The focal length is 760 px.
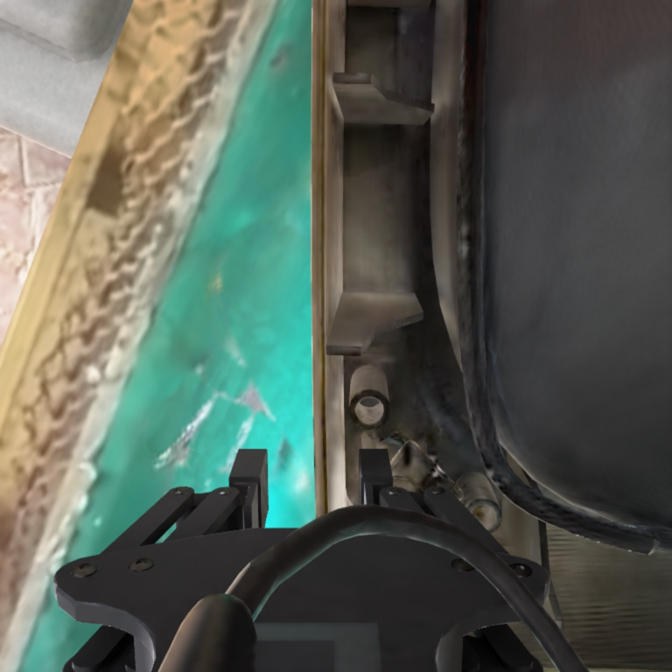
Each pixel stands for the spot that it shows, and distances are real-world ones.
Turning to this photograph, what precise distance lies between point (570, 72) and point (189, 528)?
0.405 ft

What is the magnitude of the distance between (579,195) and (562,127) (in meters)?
0.015

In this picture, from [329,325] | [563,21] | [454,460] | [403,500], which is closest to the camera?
[563,21]

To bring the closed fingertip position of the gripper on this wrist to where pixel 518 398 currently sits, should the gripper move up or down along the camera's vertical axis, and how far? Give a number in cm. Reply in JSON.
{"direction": "up", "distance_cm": 2.4}

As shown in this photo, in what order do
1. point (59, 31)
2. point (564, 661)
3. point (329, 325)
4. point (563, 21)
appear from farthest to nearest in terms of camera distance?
point (59, 31)
point (329, 325)
point (563, 21)
point (564, 661)

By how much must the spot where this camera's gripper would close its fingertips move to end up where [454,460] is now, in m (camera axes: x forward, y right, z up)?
(0.090, 0.053, -0.009)

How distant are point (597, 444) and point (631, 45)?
0.095 m

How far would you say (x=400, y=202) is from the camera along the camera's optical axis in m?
0.277

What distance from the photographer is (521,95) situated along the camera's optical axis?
0.545 feet

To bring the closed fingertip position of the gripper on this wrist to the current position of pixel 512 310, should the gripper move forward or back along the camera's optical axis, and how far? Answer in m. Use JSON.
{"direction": "back", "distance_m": 0.023}

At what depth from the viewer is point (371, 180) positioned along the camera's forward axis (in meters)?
0.275

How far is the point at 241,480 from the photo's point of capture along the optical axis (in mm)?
188

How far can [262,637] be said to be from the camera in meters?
0.119

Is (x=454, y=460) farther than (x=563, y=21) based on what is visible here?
Yes

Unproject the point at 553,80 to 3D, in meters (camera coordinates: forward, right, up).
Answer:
(0.158, 0.045, 0.053)

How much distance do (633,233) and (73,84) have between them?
0.677 metres

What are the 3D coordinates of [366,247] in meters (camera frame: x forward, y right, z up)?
(0.281, 0.011, 0.033)

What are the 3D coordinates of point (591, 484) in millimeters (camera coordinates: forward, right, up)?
(200, 67, -39)

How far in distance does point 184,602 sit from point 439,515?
2.55 inches

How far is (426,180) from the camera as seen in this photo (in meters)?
0.275

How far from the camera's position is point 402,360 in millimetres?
290

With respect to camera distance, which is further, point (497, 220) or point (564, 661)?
point (497, 220)

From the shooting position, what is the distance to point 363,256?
281mm

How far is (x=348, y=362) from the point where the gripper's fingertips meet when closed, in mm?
88

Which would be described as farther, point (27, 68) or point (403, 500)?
point (27, 68)

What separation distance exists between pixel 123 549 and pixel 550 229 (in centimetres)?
11.3

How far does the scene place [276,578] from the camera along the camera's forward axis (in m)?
0.062
